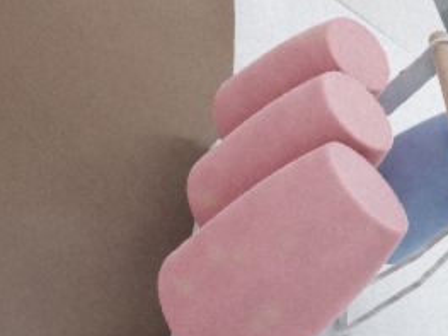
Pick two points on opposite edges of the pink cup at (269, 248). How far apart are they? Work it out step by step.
Physical size ≈ 7.0 cm
Opposite edges: (231, 203), (332, 322)
Apparent size = √((332 - 231)² + (322 - 203)²) = 156 px
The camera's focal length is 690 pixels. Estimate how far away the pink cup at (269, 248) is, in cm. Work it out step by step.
Depth = focal length · physical size / apparent size = 690 · 7.0 / 156 = 31.0 cm
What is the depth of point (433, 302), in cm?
60.6
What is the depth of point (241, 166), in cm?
37.3
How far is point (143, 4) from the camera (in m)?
0.598
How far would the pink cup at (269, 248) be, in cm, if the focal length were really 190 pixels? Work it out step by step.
Depth = focal length · physical size / apparent size = 190 · 7.0 / 156 = 8.5 cm
